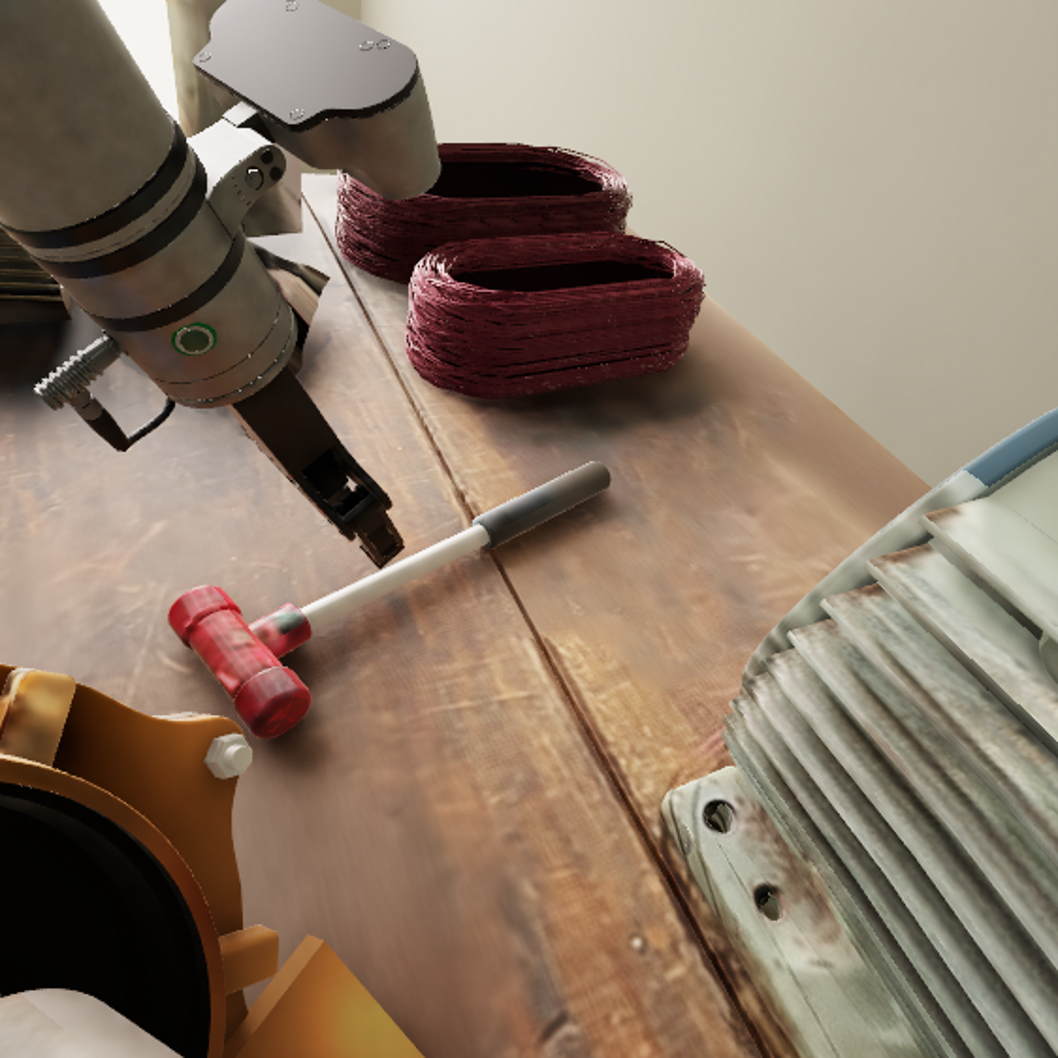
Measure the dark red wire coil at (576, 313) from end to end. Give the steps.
Physical size ≈ 26.0 cm
Endpoints: (407, 323), (700, 306)
Size in the image = √((700 - 407)² + (323 - 306)²) = 293 px
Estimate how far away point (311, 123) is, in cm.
24.3
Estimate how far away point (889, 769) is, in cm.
26.6
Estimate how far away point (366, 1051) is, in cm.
26.3
